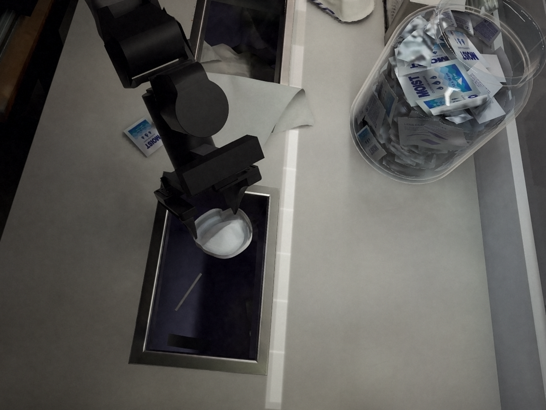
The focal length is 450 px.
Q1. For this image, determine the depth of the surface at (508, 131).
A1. Approximately 74.1 centimetres

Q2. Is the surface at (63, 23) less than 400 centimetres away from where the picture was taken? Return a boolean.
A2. True

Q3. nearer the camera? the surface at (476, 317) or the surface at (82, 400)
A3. The surface at (82, 400)

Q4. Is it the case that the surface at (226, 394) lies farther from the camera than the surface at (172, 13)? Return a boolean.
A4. False

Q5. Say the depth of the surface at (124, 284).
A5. Approximately 63.5 centimetres

